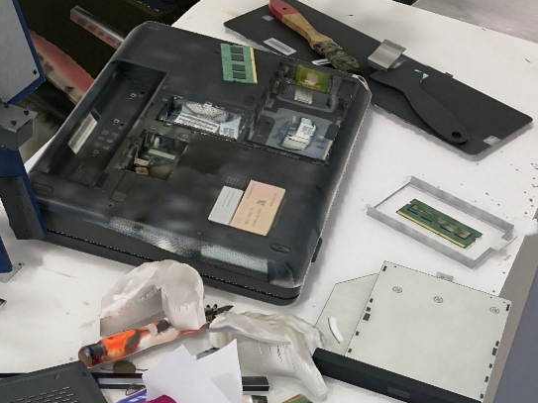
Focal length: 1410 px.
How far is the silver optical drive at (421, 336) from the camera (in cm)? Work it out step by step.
Physical size ≈ 12.6 cm
Edges: (325, 305), (495, 361)
Size in pixels = √((495 − 325)² + (361 − 305)²) = 179 px
Depth = focal length × physical size / size in pixels = 1410 × 12.6 / 179 = 99.3 cm
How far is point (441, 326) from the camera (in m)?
1.007
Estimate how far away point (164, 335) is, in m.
0.968
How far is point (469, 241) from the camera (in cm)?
111.7
